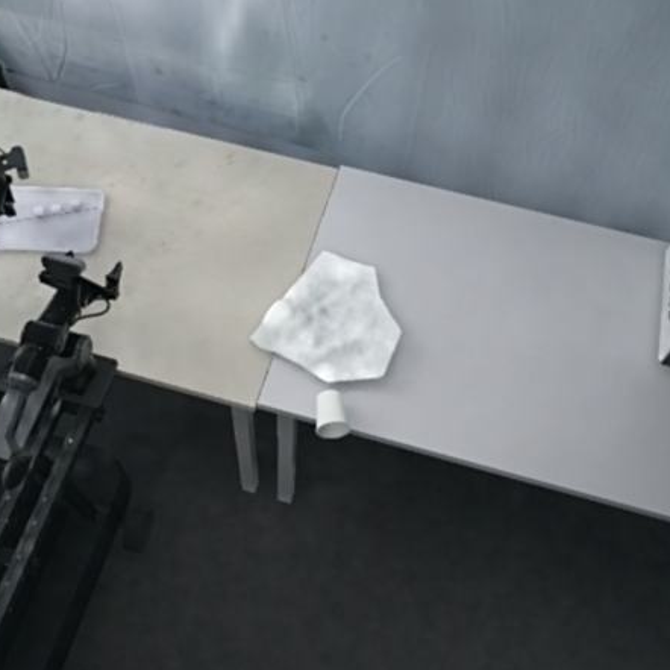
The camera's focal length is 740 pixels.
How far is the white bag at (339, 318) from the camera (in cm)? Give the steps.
Physical size ≈ 26.5 cm
Endpoints: (288, 292), (395, 347)
Size in pixels = √((395 - 288)² + (347 - 292)²) = 120 px
Distance = focal length · physical size / size in pixels = 740 · 26.5 / 120 = 163.4 cm
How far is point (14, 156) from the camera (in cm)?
162.7
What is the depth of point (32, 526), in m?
1.457
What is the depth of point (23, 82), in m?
2.160
